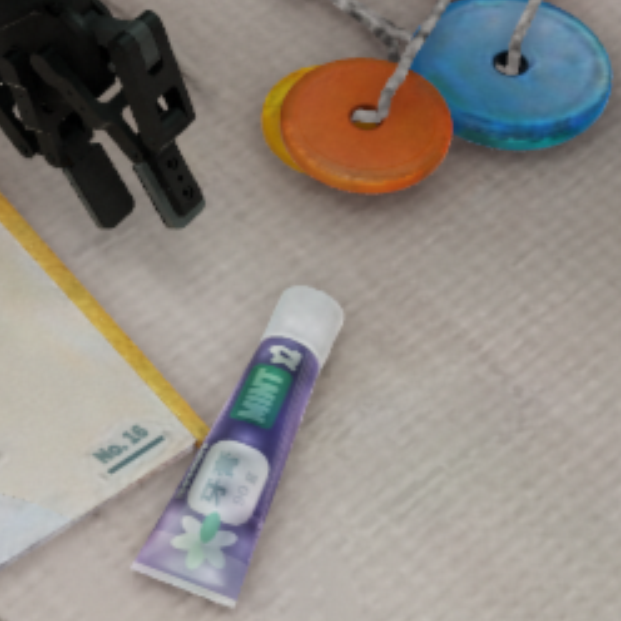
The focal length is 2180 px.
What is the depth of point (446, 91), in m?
1.137
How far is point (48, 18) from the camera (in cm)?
96.1
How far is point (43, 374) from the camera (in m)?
1.027
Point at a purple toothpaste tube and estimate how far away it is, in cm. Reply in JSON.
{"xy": [249, 446], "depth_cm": 98.1}
